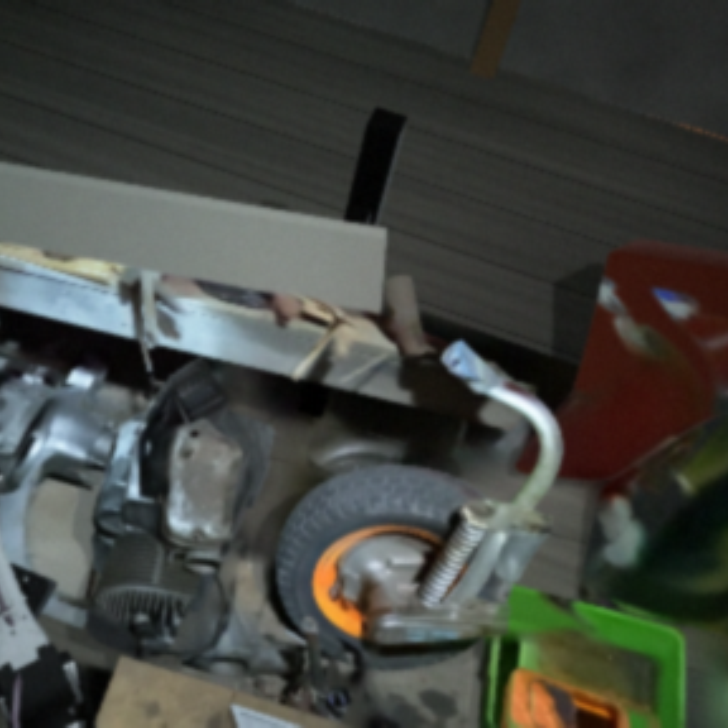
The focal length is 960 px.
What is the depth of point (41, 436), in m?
1.659
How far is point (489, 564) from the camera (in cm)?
138.1
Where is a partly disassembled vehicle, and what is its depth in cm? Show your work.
Position in the image: (390, 532)
Opposite edges: (369, 465), (508, 601)
Apparent size = √((508 - 369)² + (601 - 465)²) = 194 px
Real size ≈ 30.2 cm
Depth = focal length × real size / apparent size = 960 × 30.2 / 194 = 149.4 cm
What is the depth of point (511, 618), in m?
1.675
